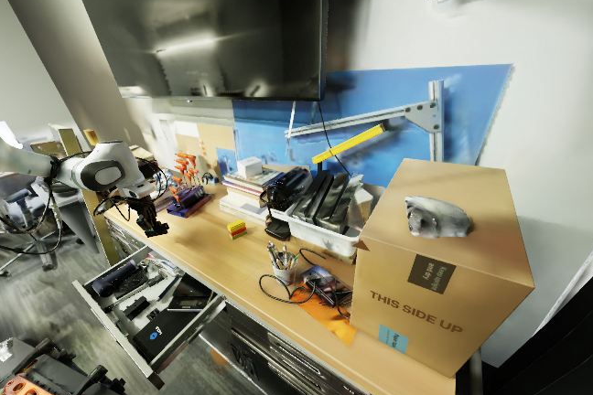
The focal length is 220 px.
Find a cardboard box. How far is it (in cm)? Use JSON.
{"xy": [427, 263], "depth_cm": 35.6}
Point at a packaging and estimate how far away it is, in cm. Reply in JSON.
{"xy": [365, 200], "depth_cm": 72.7}
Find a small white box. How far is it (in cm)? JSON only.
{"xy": [246, 165], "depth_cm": 92.2}
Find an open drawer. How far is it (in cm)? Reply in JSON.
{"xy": [137, 256], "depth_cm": 101.8}
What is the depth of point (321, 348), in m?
0.532
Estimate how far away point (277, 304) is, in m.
0.637
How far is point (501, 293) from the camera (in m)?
0.315
